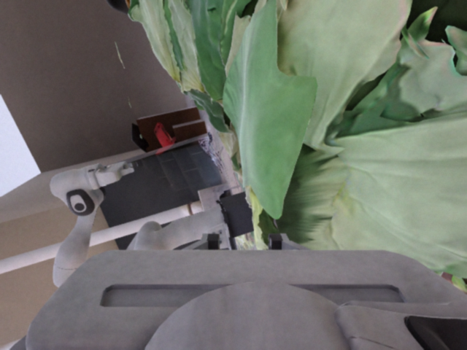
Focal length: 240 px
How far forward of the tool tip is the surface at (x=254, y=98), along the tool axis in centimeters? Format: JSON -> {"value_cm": 14.9}
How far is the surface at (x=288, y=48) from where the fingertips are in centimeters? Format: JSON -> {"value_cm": 25.1}
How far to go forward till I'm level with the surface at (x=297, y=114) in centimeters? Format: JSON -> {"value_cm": 3.8}
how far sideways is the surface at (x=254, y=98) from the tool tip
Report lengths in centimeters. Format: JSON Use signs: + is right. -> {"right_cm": 2.0}
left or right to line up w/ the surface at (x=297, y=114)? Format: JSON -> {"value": "right"}
